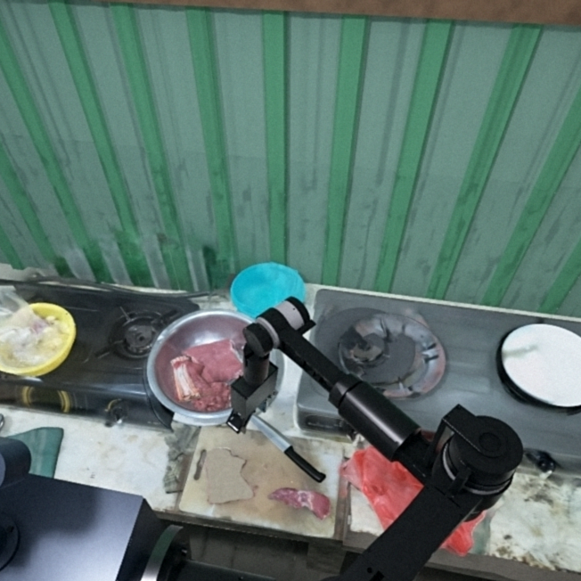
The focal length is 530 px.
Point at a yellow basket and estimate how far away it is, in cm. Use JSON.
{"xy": [60, 314], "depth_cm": 142.2}
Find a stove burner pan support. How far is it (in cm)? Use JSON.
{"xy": [387, 326], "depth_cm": 129.9}
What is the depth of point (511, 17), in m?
0.875
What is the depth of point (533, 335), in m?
1.244
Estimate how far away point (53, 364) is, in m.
1.347
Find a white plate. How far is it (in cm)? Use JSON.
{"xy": [553, 380], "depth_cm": 117.9}
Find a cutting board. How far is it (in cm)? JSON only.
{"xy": [237, 491], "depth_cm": 119.3}
